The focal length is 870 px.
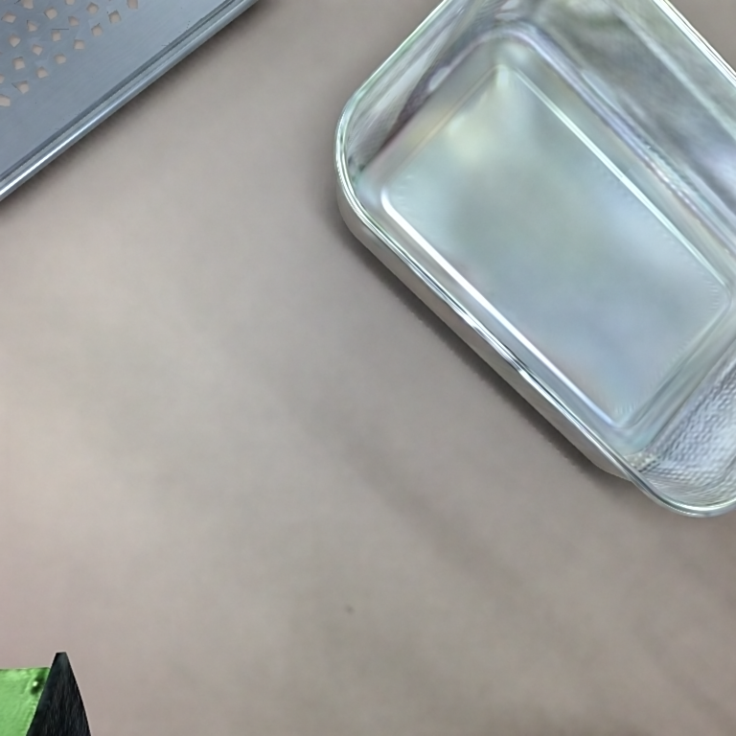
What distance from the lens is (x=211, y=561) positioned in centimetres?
31.0

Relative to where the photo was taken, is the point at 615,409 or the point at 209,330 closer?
the point at 209,330

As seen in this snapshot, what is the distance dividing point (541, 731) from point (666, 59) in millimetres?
253

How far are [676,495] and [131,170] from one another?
22.3 cm

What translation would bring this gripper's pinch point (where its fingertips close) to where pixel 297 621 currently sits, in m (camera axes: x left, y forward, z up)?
(0.033, 0.213, -0.058)

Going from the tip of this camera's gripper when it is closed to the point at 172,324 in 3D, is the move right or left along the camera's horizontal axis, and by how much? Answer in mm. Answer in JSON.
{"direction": "left", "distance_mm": 78}

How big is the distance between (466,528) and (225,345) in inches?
4.47

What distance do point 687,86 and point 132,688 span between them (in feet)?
0.950

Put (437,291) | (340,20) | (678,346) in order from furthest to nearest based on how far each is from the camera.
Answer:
(678,346) > (340,20) > (437,291)

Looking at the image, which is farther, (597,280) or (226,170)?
(597,280)

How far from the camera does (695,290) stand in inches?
13.79

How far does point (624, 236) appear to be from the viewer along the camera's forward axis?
1.131 feet

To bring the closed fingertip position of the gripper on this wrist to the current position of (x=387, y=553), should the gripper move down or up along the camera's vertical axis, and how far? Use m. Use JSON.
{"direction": "down", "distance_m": 0.035}

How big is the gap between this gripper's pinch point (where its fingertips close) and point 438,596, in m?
0.230

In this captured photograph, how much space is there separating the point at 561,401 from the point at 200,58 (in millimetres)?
178

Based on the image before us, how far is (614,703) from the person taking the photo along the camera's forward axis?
1.111 ft

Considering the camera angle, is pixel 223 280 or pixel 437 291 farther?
pixel 223 280

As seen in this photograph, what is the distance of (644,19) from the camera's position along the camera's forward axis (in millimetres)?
299

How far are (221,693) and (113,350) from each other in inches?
5.04

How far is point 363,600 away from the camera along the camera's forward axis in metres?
0.320

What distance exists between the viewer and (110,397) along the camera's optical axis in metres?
0.305

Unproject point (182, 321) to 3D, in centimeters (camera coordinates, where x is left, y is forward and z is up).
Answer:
(6.6, 31.1, 1.7)

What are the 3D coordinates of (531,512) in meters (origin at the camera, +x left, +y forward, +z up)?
(-0.063, 0.334, -0.056)

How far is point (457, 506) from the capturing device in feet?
1.078

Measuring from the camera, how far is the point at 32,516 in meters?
0.299

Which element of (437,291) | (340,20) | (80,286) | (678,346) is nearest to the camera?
(437,291)

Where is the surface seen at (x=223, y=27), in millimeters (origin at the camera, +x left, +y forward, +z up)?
(53, 317, 125)
